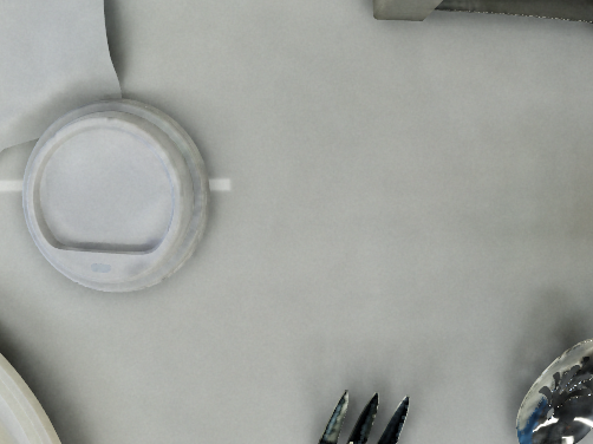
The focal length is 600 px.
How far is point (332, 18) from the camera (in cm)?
26.2
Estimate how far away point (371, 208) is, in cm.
26.9
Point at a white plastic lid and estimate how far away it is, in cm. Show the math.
Pixel: (85, 220)
Opposite edges: (116, 98), (116, 291)
Span in the image = 291 − 98 = 193 px
True span ≈ 9.0 cm
Depth = focal length × true span ÷ span in the image = 600 × 9.0 ÷ 193 = 28.0 cm
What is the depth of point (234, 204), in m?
0.274
